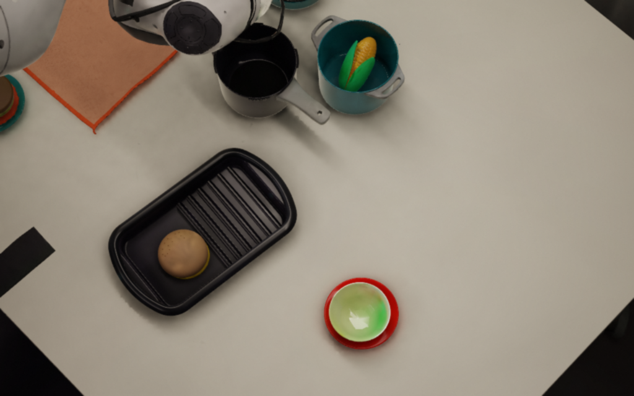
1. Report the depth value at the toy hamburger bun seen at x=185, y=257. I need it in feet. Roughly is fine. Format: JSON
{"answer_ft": 6}
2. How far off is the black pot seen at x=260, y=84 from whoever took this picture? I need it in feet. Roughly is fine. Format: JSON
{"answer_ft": 6}
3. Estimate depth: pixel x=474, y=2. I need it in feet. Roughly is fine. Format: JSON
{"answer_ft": 6}
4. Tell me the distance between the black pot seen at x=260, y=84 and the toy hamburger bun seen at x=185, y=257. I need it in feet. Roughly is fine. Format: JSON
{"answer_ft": 1}
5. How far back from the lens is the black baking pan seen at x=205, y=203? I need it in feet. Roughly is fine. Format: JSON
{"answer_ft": 6}
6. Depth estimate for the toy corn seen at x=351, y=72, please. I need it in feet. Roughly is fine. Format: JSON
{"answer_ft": 6}
